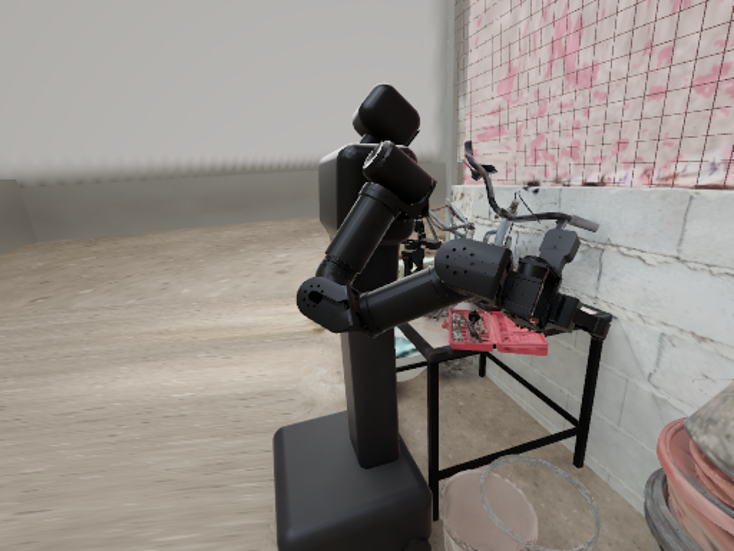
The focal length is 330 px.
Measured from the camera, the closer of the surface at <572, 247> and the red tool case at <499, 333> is the surface at <572, 247>.
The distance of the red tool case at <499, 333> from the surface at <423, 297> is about 0.56 meters.
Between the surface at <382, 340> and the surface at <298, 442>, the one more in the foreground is the surface at <382, 340>.
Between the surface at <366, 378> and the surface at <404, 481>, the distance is 0.35 meters.
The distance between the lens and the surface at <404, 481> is 1.00 meters.
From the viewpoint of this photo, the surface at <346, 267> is 0.64 meters away.
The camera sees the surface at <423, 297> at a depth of 0.54 meters.
